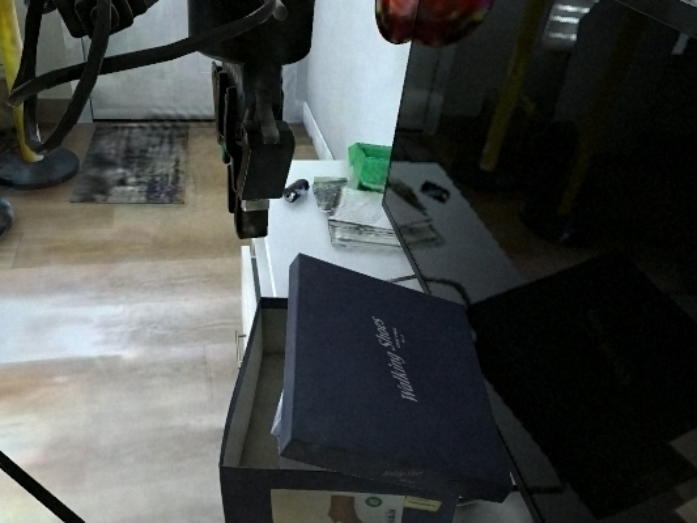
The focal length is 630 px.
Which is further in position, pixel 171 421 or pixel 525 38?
pixel 171 421

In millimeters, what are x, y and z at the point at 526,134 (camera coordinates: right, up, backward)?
(219, 157, -779)

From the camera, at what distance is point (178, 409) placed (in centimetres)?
168.9

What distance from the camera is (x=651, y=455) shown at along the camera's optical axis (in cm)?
57.4

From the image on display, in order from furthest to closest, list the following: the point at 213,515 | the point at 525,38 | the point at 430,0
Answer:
the point at 213,515 > the point at 430,0 > the point at 525,38

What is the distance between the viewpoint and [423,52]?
1116mm

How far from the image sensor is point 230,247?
2339 mm

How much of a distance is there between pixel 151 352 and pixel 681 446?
1578 mm

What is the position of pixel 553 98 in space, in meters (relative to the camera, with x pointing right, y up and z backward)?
(0.233, 0.185, -0.718)

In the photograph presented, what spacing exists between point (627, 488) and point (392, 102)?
5.073ft

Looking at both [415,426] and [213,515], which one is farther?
[213,515]

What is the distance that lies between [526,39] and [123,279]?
1697 mm

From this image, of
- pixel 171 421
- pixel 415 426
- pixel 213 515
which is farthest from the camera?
pixel 171 421

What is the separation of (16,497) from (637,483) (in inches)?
53.75

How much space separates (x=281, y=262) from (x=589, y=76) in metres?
0.717

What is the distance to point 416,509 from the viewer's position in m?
0.733

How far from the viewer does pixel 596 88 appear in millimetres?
642

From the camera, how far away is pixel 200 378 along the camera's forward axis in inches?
70.44

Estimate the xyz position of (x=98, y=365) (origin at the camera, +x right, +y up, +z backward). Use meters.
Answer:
(-0.706, -0.294, -1.794)

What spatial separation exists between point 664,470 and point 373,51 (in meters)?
1.826

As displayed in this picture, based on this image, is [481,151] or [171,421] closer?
[481,151]

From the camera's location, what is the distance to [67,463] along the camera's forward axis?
152.2 cm

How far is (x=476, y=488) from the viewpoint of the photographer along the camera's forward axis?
28.09 inches
